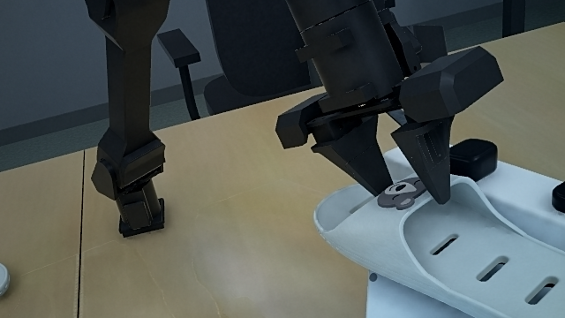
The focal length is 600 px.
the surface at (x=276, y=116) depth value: 1114 mm
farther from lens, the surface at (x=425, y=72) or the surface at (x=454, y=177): the surface at (x=454, y=177)
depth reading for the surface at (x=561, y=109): 967 mm
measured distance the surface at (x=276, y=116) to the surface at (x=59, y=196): 402 mm
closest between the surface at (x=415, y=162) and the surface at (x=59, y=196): the surface at (x=415, y=162)
